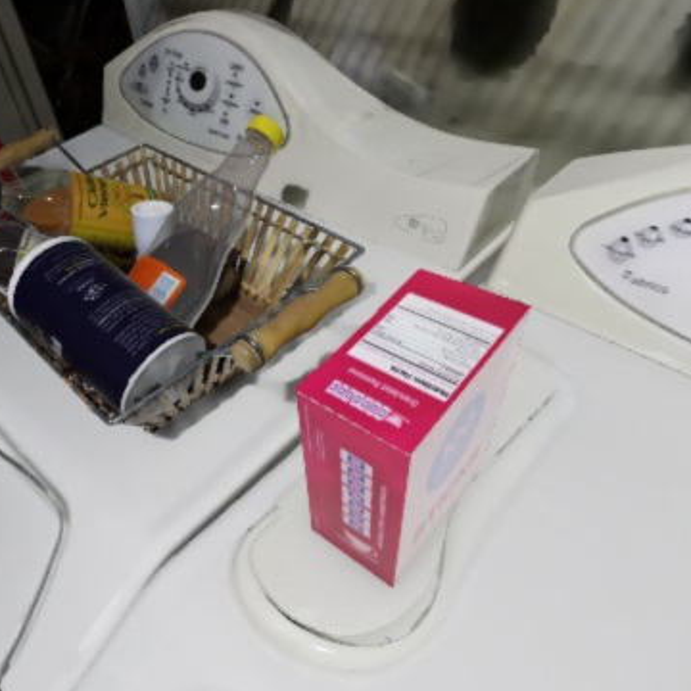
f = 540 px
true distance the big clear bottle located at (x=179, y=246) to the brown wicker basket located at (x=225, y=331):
9.8 cm.
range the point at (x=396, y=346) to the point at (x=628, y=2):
64.0 cm.
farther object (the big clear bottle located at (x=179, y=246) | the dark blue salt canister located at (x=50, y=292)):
The big clear bottle.
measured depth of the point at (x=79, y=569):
37.4 cm.
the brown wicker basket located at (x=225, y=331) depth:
52.3 cm.
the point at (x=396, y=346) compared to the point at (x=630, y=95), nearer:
The point at (x=396, y=346).
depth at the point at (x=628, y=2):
72.1 cm.
